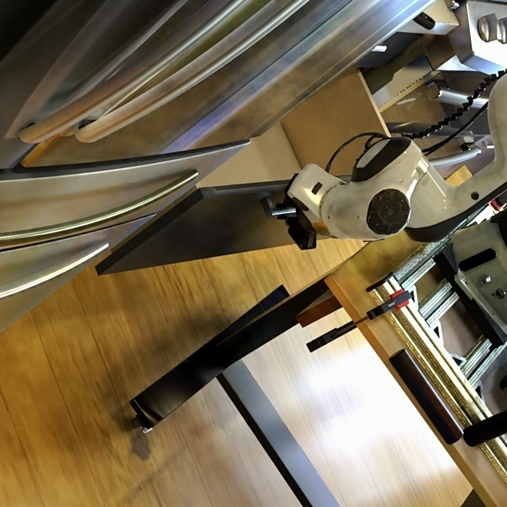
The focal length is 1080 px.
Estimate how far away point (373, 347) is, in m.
1.847
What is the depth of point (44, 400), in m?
2.213
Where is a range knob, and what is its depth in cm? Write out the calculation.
Pixel: (487, 22)
Edge pixels: (485, 15), (491, 41)
Apparent size = sqrt((491 - 485)^2 + (41 - 15)^2) = 27 px
Physical size ≈ 5.4 cm
Depth = focal length * physical size / apparent size = 1080 * 5.4 / 27 = 216.0 cm
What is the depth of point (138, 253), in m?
1.892
